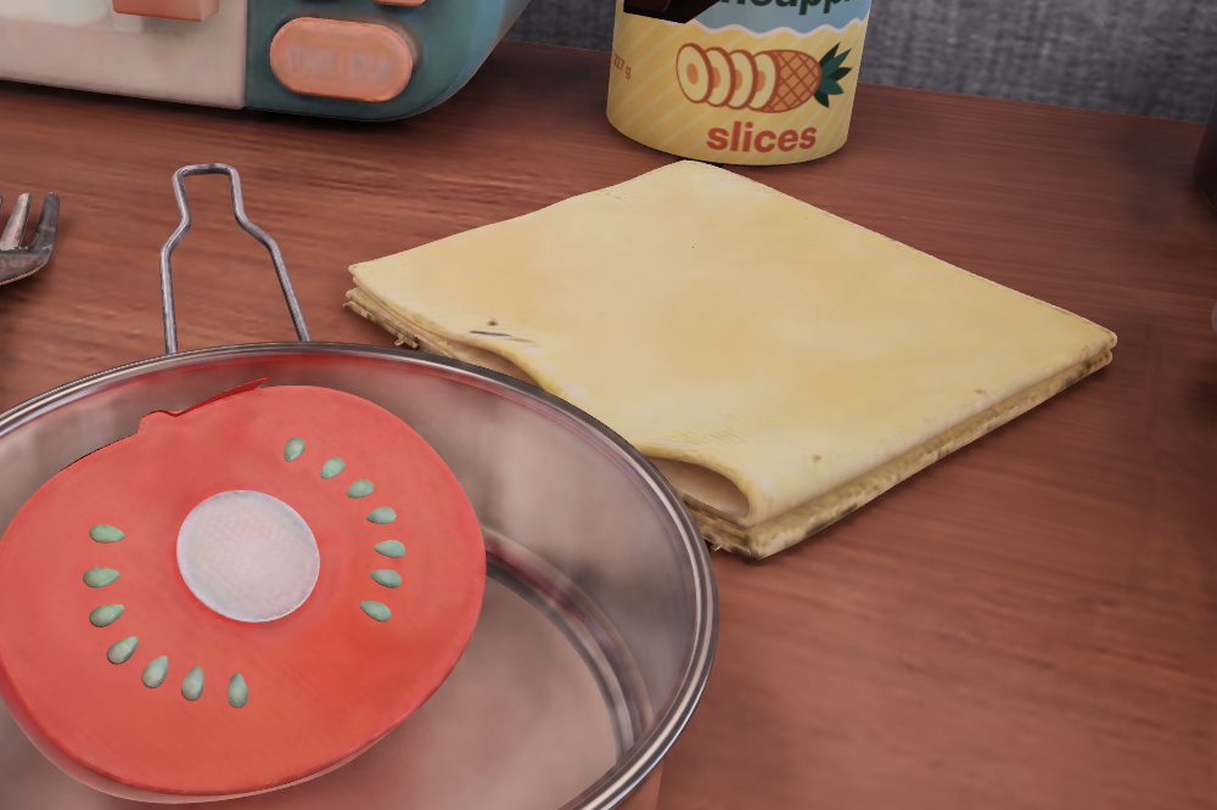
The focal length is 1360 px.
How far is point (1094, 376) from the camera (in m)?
0.256
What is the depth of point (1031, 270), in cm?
29.7
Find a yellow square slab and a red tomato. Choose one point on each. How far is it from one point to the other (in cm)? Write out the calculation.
Yellow square slab: pixel (861, 376), depth ≈ 23.6 cm
Red tomato: pixel (303, 522), depth ≈ 15.8 cm
Offset across the image ≈ 9.0 cm
Depth offset = 23.6 - 15.8 = 7.8 cm
Straight-line distance = √(offset across the image² + depth offset²) = √(9.0² + 7.8²) = 11.9 cm
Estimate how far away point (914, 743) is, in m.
0.172
